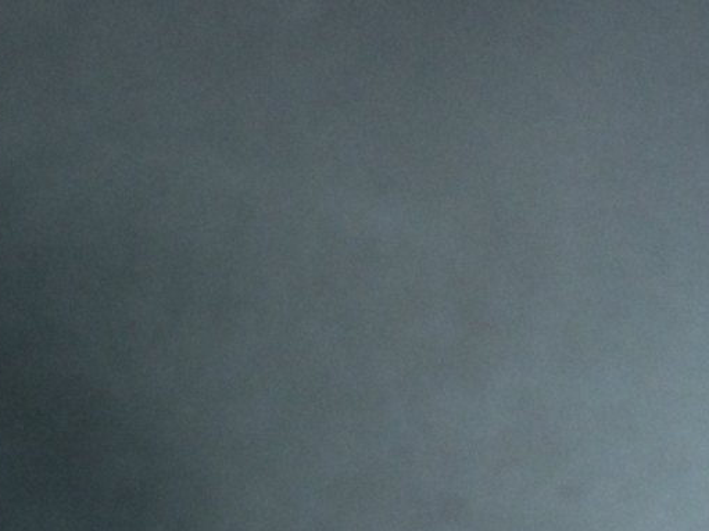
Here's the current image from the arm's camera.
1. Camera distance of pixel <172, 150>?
23.0 cm from the camera.
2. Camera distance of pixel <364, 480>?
20.2 cm from the camera.
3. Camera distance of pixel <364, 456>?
20.3 cm from the camera.
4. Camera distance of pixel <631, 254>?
22.4 cm from the camera.
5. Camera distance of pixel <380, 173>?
23.0 cm from the camera.
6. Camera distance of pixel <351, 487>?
20.1 cm from the camera.
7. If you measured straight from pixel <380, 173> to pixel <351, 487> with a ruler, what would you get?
About 7.9 cm.
